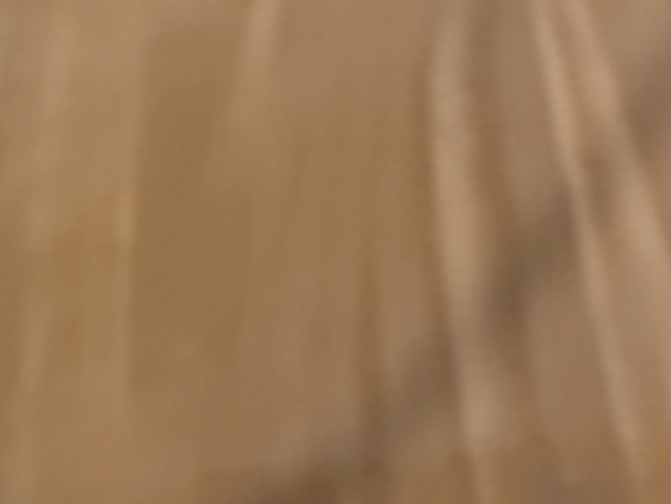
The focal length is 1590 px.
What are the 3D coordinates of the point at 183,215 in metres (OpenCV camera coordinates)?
(-0.030, -0.007, 0.326)

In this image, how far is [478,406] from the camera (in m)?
0.29

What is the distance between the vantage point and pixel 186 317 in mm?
309

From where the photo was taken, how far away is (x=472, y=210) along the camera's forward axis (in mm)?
320

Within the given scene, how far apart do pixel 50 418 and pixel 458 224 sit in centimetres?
8.7

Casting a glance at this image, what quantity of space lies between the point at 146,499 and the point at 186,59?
11.3 cm

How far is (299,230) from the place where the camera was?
0.32 meters

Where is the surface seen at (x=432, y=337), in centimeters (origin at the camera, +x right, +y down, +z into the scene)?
(1.8, 1.6, 30.0)

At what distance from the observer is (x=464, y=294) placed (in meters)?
0.31

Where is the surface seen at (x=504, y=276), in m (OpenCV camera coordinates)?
(0.033, 0.005, 0.308)

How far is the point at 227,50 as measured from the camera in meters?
0.36

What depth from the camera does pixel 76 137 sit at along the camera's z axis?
1.126ft

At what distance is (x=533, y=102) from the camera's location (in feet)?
1.11

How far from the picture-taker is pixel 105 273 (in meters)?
0.32
